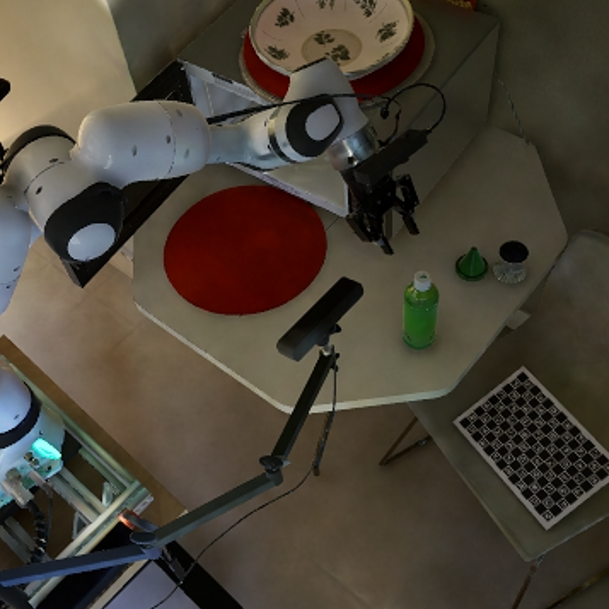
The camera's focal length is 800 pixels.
nearer of the green bottle seen at (x=415, y=311) and the red round placemat seen at (x=251, y=255): the green bottle
point (x=481, y=140) depth: 6 ft
3D distance between the bowl seen at (x=330, y=17) and the checkered board seen at (x=545, y=475): 3 ft
the bowl seen at (x=330, y=17) camera distance: 6 ft
lens-to-checkered board seen at (x=545, y=475) distance: 5 ft
point (x=108, y=198) camera depth: 4 ft
point (x=5, y=406) vs point (x=553, y=60) nearer camera: point (x=5, y=406)
